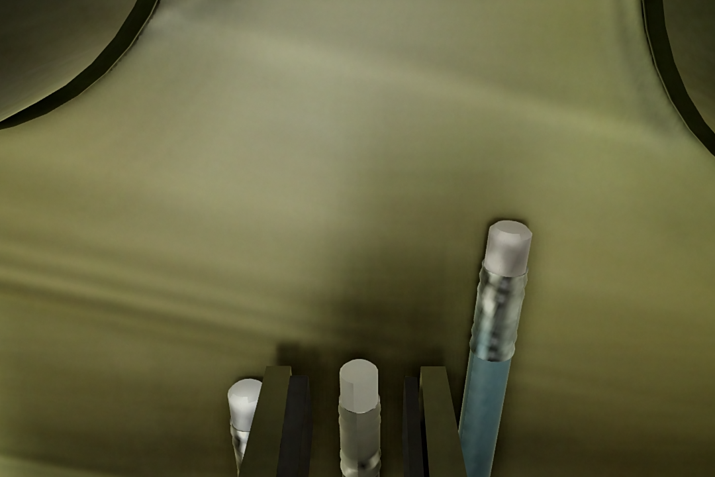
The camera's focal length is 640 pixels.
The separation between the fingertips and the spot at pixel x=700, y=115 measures 70mm.
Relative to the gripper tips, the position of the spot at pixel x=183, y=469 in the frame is lower.
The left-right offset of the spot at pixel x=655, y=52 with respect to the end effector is 42mm to the right.
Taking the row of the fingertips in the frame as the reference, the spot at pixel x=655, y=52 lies above it.
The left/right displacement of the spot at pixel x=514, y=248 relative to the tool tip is 24mm to the right.
